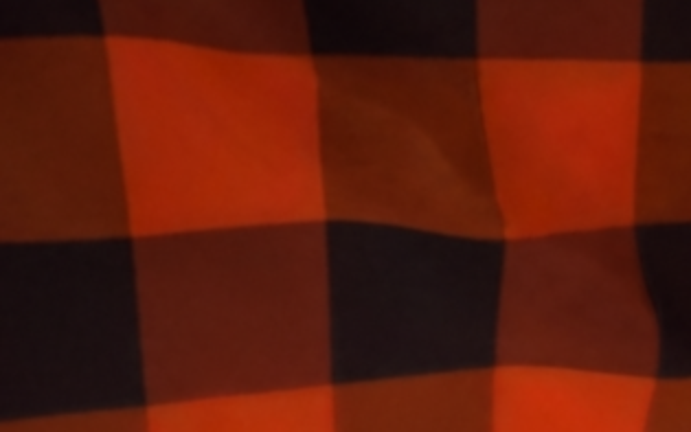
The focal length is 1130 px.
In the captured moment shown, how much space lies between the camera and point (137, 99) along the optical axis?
0.774 ft

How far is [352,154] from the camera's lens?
0.242 m

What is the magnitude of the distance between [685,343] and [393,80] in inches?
3.98

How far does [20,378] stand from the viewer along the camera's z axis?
0.816 feet

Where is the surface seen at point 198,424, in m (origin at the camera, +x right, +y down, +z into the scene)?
(-0.032, 0.046, 0.261)

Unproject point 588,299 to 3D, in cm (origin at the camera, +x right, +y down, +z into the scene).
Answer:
(5.8, 2.0, 26.6)

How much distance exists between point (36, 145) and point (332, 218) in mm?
62

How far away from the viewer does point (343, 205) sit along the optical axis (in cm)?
25.1

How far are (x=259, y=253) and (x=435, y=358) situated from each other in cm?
5.1

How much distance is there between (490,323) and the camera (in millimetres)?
269

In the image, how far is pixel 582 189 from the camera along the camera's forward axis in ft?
0.861

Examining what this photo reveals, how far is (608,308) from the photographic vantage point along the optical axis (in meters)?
0.267

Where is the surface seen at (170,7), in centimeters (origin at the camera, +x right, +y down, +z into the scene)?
(-3.3, -4.0, 22.6)

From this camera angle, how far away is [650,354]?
271 mm

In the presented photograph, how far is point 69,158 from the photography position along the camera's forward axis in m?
0.233

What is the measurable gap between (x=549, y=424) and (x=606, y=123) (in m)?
0.079
